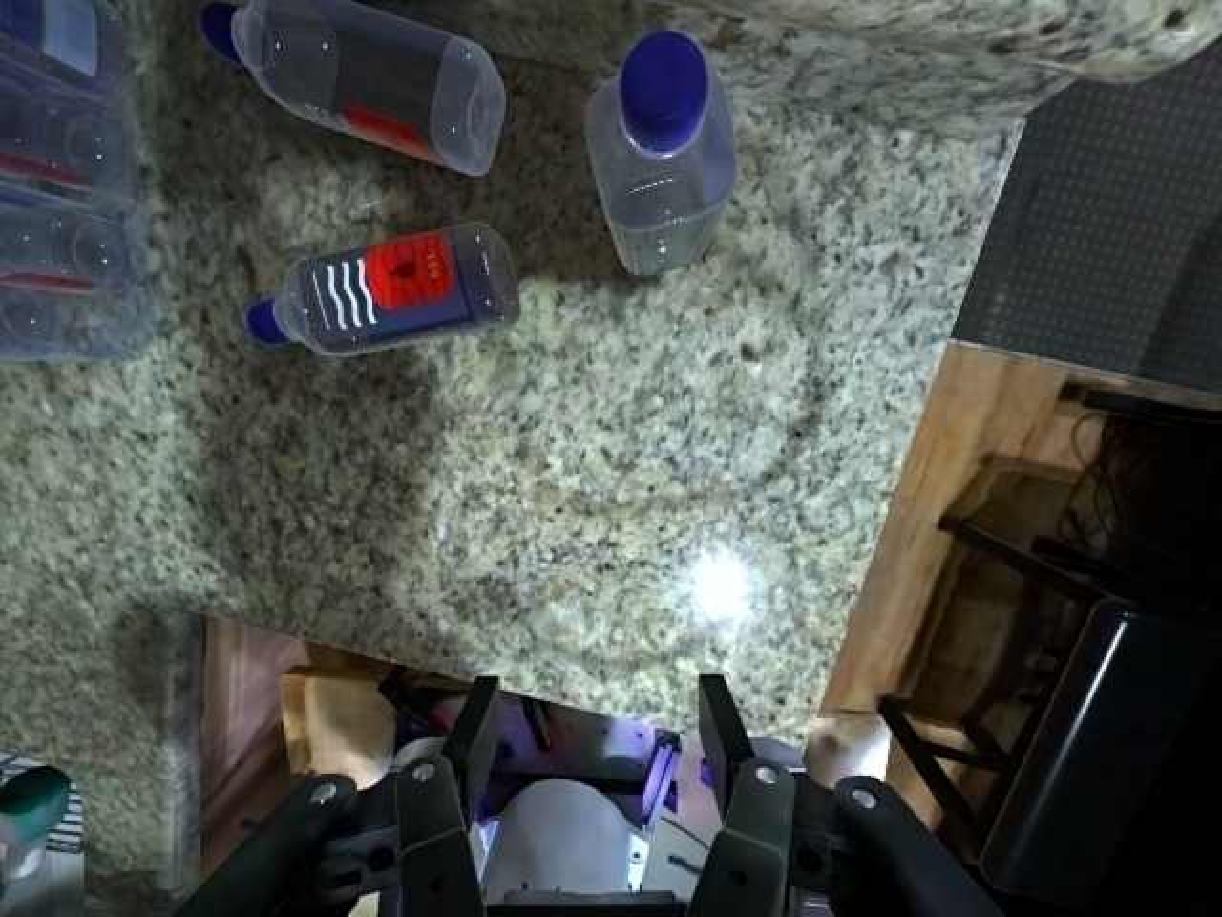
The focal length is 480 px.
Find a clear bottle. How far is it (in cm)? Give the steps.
Location: (688, 203)
Opposite edges: (596, 183), (738, 157)
Size in the image = sqrt((738 - 596)^2 + (183 - 157)^2) = 144 px
True size: about 6.0 cm
Depth = focal length * true size / size in the image = 480 * 6.0 / 144 = 20.0 cm
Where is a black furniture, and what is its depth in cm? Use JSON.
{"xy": [1079, 761], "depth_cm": 80.7}
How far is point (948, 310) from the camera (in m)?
0.325
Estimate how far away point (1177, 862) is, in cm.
82.7
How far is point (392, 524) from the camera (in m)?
0.393
